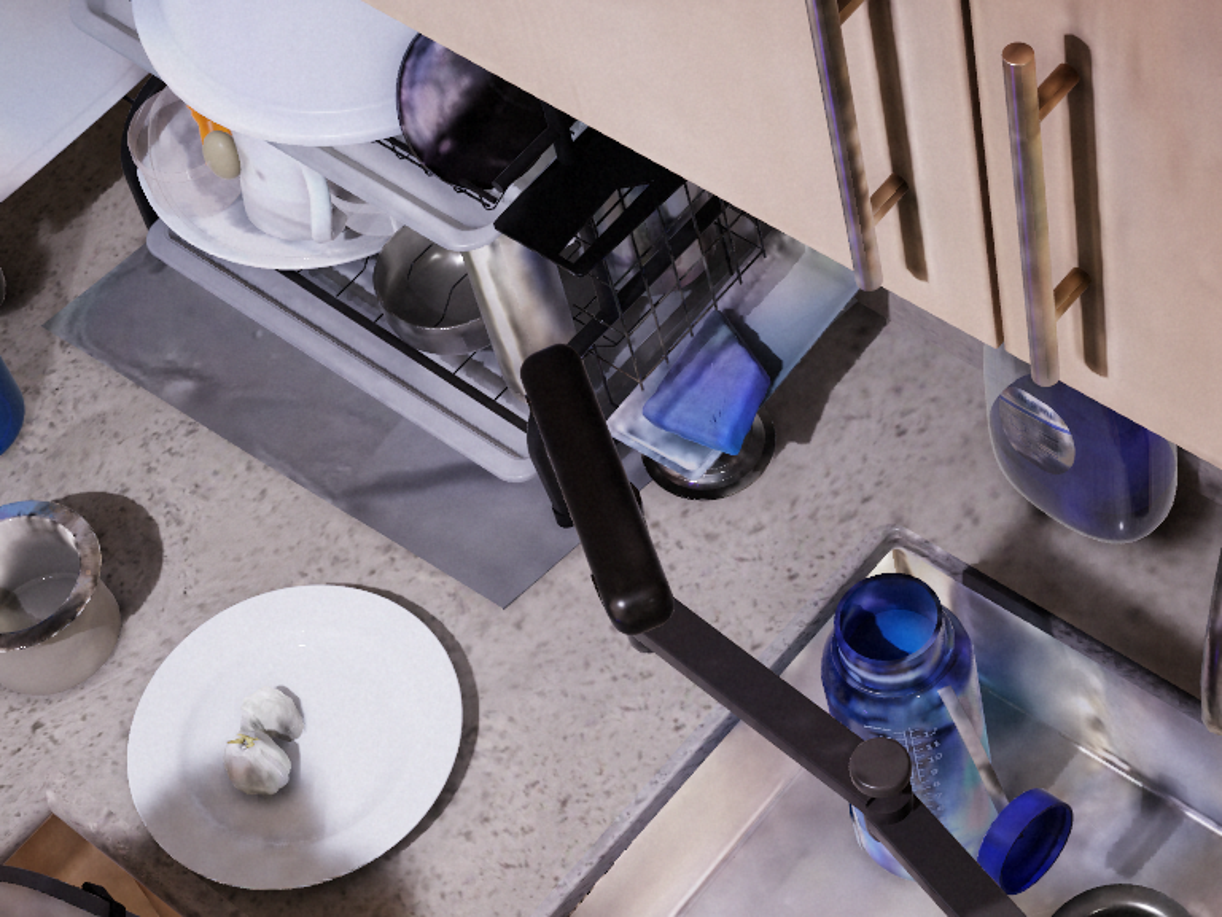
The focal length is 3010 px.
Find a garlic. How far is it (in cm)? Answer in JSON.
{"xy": [260, 766], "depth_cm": 190.2}
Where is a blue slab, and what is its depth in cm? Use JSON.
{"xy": [712, 362], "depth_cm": 194.7}
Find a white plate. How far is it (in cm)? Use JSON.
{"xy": [185, 798], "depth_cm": 192.3}
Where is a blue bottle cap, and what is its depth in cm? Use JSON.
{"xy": [1030, 847], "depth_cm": 184.9}
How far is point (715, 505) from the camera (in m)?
1.999
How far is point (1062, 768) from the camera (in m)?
2.022
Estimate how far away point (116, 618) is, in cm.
201.8
